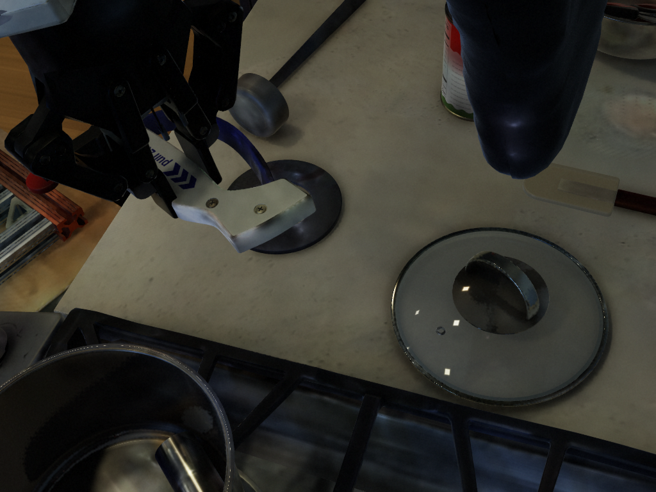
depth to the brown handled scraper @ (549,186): 73.0 centimeters
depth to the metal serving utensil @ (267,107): 76.2 centimeters
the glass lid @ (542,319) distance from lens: 61.3 centimeters
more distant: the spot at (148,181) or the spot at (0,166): the spot at (0,166)
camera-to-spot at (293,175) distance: 76.3 centimeters
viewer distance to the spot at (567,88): 29.6 centimeters
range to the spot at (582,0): 27.5 centimeters
